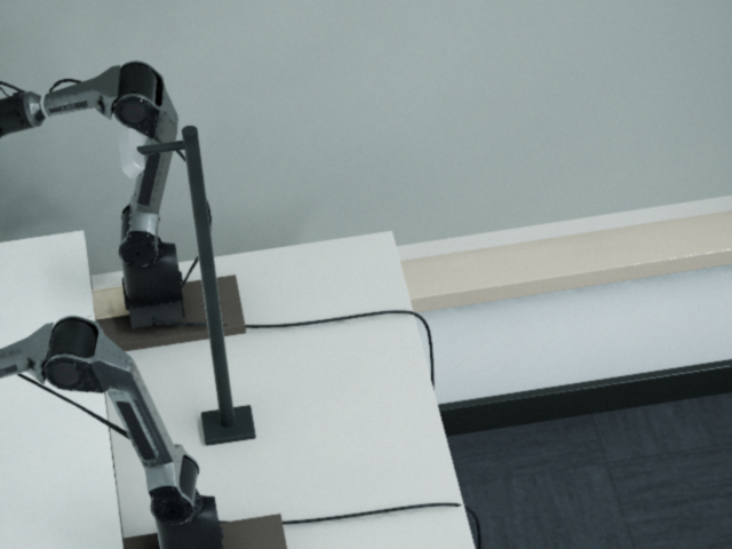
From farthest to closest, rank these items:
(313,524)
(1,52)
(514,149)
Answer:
(514,149)
(1,52)
(313,524)

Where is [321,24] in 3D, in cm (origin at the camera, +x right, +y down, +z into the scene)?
(-7.6, -43.3, 478.2)

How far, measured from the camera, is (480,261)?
5.133 m

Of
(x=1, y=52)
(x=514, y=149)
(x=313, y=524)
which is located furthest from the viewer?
(x=514, y=149)

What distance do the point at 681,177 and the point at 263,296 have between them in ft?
3.161

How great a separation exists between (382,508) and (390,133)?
0.989 meters

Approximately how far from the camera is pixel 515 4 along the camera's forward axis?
189.76 inches

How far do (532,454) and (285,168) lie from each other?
2.477 ft

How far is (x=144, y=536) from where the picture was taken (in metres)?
4.134

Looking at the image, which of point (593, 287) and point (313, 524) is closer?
point (313, 524)

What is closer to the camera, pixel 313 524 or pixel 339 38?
pixel 313 524

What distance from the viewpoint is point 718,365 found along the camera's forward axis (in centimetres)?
529.4

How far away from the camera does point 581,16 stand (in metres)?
4.860

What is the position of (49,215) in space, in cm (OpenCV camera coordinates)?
(-56.7, -10.6, 495.0)

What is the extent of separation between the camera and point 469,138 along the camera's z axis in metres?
4.992

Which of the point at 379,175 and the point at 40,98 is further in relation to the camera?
the point at 379,175

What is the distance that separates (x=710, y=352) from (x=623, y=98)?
59.8 cm

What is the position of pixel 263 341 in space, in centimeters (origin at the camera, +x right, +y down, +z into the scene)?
(-16.6, 10.9, 448.4)

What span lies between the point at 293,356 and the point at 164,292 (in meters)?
0.237

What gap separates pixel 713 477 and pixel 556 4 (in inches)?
38.08

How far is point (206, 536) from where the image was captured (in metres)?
4.018

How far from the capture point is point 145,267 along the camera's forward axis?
4439 mm

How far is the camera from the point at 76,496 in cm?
417.8
